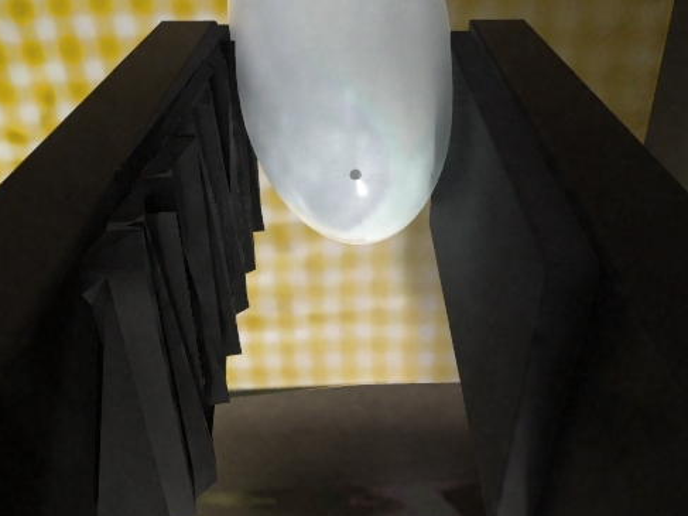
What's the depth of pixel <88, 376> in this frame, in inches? 1.5 in
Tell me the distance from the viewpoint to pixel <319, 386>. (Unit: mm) 399 mm
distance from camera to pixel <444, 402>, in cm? 97.4 cm
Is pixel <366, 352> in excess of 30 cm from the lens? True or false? true
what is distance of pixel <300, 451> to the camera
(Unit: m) 1.031 m
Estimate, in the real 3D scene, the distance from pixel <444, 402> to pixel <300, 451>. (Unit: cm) 24.9 cm
